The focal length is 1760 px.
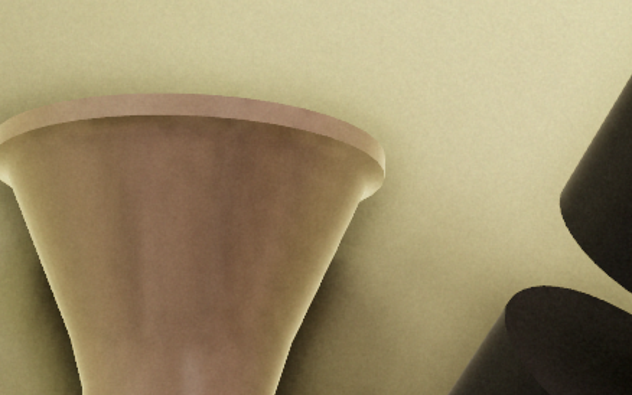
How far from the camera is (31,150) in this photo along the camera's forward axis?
3.79 inches

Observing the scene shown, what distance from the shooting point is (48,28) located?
11.8cm

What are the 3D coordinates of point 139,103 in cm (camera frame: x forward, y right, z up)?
(9.2, -0.9, 0.5)

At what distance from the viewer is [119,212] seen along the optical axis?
94 millimetres

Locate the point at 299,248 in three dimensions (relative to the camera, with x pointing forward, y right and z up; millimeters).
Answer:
(97, -1, -3)

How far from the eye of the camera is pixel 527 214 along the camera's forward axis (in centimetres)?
11.7

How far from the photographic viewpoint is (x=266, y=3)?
12.1 centimetres

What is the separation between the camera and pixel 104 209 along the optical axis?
0.094 meters

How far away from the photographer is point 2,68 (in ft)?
0.380

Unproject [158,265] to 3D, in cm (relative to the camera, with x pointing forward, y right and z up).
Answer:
(9.4, -0.8, -0.4)

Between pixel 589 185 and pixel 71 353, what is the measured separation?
4.3cm

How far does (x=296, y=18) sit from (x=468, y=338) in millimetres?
25

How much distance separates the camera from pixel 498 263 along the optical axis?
11.6cm

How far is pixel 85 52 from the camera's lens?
117mm
